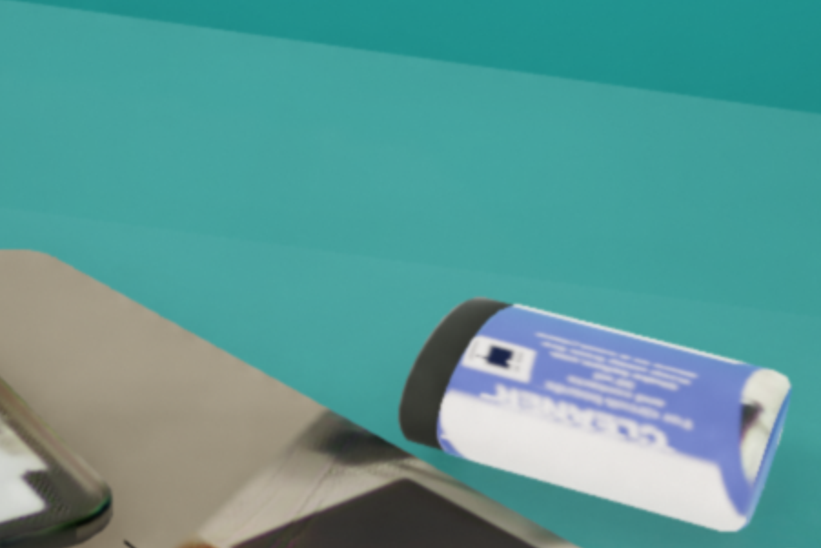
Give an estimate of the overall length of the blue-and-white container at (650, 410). 5.0 centimeters
